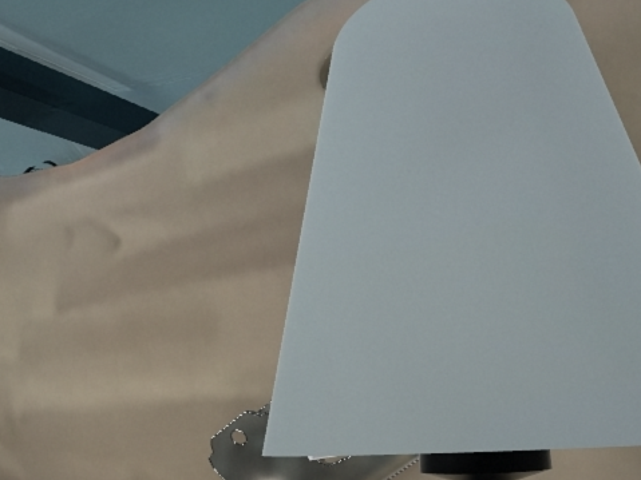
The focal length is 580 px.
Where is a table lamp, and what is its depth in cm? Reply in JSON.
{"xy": [470, 325], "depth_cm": 14.4}
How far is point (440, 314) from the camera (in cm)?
14.8
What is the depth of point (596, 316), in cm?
14.5
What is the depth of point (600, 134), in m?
0.18
